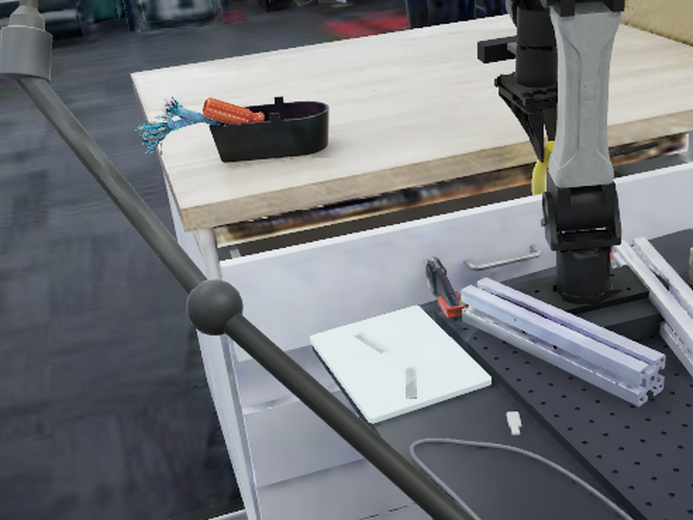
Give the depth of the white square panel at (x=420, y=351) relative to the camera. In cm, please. 110
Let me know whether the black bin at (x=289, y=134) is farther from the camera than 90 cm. Yes.
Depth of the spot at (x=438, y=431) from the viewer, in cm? 97
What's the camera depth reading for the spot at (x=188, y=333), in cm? 271
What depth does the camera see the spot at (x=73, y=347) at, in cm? 271
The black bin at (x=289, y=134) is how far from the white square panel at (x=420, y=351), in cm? 43
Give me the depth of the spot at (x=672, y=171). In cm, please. 134
